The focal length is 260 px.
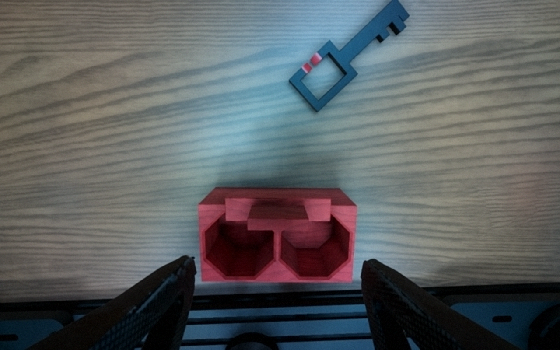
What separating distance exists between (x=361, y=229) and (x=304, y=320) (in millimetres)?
89

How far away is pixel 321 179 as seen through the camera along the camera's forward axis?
214 mm

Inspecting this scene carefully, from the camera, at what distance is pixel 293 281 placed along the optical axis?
177 mm

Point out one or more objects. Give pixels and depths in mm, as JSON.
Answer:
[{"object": "caddy", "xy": [277, 217], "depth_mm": 129}, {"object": "black key", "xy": [395, 16], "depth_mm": 185}]

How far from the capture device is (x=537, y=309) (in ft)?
0.68

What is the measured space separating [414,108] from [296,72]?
3.79 inches

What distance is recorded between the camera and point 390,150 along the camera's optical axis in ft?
0.69

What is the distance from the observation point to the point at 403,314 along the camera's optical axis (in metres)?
0.07

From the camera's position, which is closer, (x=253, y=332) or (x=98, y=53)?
(x=98, y=53)

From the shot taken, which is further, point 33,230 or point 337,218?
point 33,230

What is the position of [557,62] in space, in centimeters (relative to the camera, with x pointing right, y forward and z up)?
(21.1, 19.9, 8.6)

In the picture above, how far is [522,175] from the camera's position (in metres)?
0.21

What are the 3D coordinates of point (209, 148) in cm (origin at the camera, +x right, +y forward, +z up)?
(-5.6, 20.8, 2.1)

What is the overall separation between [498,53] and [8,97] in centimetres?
37.3

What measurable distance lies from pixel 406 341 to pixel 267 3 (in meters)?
0.21

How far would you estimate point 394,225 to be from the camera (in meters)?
0.22

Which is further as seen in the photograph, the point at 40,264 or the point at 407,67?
the point at 40,264

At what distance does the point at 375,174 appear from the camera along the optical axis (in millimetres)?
213
